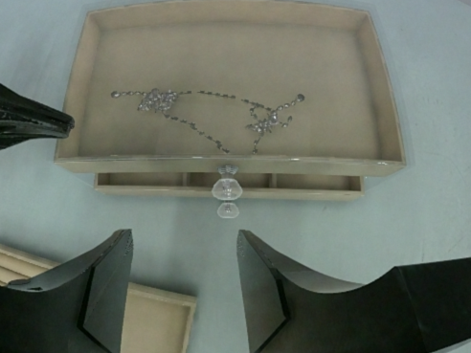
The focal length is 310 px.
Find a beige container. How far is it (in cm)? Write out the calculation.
Location: (221, 189)
Endpoints: (229, 158), (229, 199)
Size in the image = 199 - 158 = 41 px
Physical size: about 2.5 cm
Distance = focal length * physical size / size in the image = 310 * 2.5 / 41 = 18.9 cm
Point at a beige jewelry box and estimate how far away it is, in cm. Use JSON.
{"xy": [211, 101], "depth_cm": 17.3}
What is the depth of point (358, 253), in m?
0.250
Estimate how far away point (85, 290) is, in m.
0.085
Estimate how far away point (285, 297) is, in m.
0.079
